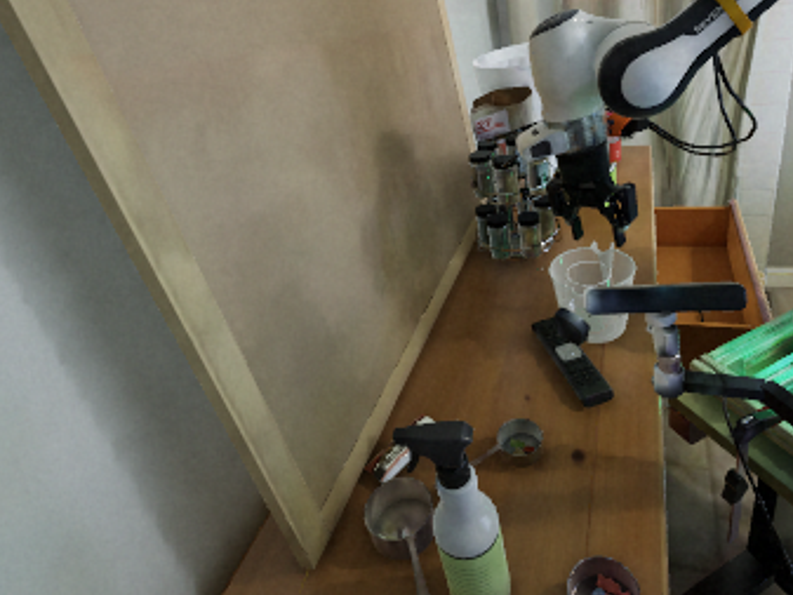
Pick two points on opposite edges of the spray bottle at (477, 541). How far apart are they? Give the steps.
True size ≈ 6.0 cm
Opposite edges: (440, 552), (500, 535)
Size in pixels = √((500 - 440)² + (552 - 535)²) = 62 px
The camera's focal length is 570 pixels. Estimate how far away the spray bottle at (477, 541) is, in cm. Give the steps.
Distance = focal length × true size / size in pixels = 570 × 6.0 / 62 = 55.2 cm
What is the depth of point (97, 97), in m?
0.45
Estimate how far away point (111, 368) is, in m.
0.58
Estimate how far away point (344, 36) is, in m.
0.81
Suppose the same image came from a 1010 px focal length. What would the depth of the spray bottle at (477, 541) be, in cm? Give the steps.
Distance = focal length × true size / size in pixels = 1010 × 6.0 / 62 = 97.7 cm
